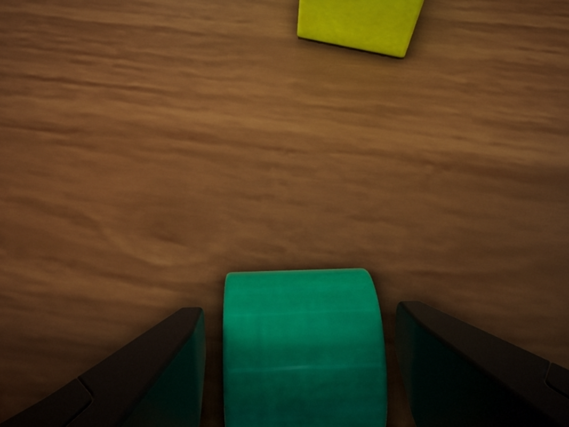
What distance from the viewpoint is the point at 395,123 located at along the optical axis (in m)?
0.139

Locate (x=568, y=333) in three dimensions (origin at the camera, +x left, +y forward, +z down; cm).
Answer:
(-6.1, 11.9, 2.6)

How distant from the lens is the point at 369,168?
13.4 centimetres

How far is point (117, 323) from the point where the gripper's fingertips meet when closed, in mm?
39

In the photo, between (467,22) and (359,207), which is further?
(467,22)

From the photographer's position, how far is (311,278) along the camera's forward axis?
11.0 centimetres

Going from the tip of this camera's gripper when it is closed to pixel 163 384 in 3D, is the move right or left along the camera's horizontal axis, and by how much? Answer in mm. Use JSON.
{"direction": "left", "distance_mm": 19}

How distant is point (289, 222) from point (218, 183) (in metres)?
0.019

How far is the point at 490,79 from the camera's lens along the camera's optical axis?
0.145 meters

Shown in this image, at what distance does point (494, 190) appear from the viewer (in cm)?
13.2

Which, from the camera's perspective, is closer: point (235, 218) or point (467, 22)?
point (235, 218)

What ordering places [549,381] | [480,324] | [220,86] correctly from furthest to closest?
[220,86] > [480,324] > [549,381]

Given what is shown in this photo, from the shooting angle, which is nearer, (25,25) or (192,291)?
(192,291)

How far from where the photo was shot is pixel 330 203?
130 millimetres

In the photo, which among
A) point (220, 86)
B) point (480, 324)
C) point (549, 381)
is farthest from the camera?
point (220, 86)

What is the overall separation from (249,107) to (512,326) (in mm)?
79

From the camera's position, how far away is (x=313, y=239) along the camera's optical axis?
12.6cm

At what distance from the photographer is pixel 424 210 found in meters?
0.130

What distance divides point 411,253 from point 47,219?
83 millimetres

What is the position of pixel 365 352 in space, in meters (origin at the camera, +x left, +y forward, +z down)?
(-0.014, 0.099, 0.025)

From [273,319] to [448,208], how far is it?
0.175ft

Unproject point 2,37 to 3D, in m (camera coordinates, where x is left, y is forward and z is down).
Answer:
(0.073, 0.146, -0.046)

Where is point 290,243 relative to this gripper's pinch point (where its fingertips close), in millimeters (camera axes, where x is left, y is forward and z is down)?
(2, 17, -16)

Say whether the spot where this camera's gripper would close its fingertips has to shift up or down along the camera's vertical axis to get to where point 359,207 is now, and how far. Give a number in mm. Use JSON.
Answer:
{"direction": "up", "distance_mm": 24}

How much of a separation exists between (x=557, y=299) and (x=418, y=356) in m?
0.048

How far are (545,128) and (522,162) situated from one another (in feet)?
0.039

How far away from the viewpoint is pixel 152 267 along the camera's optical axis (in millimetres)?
123
